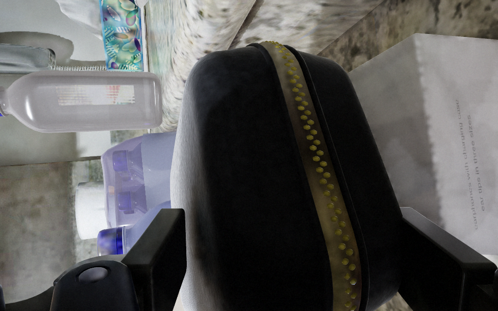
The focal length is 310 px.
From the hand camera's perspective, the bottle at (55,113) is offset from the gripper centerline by 3.0 centimeters up.
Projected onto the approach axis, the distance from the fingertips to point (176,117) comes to 28.3 centimeters.
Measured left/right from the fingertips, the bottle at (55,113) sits 21.2 centimeters left.
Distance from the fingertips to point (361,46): 15.6 centimeters.
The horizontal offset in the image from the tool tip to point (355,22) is 6.0 centimeters right.
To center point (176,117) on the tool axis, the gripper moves 10.0 centimeters left and 2.3 centimeters up.
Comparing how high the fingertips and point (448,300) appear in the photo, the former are higher.
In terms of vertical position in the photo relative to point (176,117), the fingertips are further down.
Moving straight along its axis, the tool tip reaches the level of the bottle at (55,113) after 22.8 centimeters.
